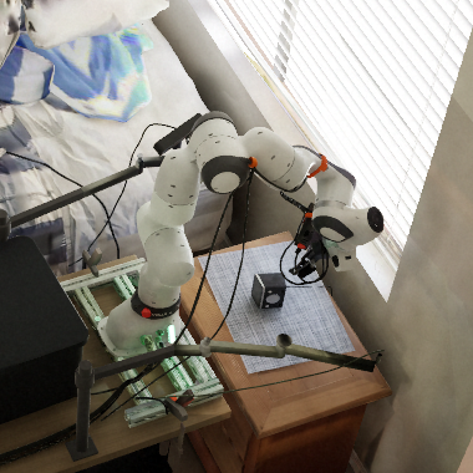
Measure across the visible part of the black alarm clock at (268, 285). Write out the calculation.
Actual span ~ 10.8 cm
Opposite edges: (268, 272), (268, 308)
Span in pixels = 308 - 272 = 36 px
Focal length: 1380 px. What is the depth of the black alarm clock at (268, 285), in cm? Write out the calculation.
Distance = focal length * actual span / span in pixels = 1380 * 10.8 / 36 = 414.0 cm
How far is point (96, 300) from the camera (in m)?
3.85
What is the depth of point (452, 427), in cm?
378.4
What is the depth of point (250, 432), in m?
3.91
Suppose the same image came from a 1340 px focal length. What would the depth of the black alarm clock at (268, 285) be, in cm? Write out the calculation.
Distance = focal length * actual span / span in pixels = 1340 * 10.8 / 36 = 402.0 cm
